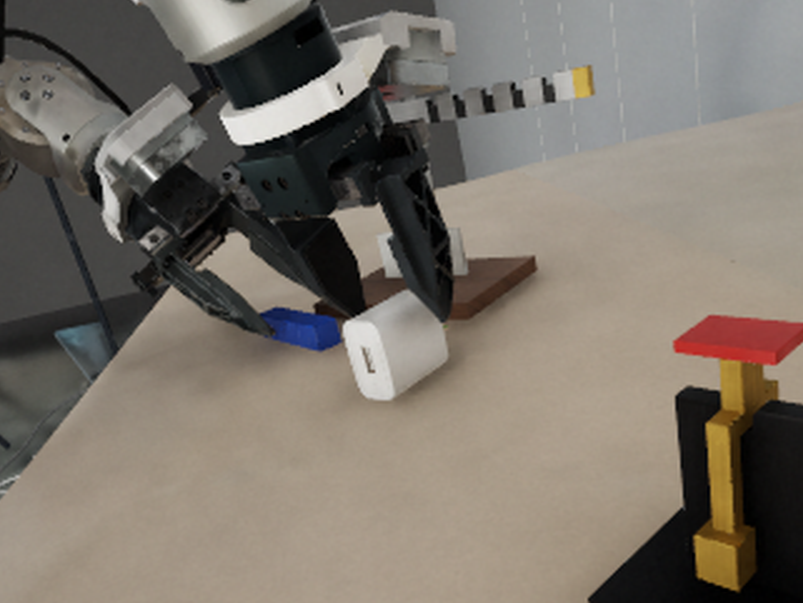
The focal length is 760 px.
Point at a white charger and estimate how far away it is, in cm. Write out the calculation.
Location: (381, 349)
Edges: (370, 308), (417, 380)
Apparent span = √((417 − 370)² + (380 − 308)²) = 86 px
True span ≈ 4.1 cm
Depth = focal length × true span / apparent span = 760 × 4.1 / 86 = 36.2 cm
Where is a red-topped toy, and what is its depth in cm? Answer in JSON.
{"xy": [749, 386], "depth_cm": 16.0}
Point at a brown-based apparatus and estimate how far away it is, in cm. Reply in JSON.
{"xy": [579, 81], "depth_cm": 38.0}
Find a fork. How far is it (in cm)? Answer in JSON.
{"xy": [308, 329], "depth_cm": 44.5}
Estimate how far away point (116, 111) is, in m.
0.452
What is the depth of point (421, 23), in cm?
33.6
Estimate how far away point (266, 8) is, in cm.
26.9
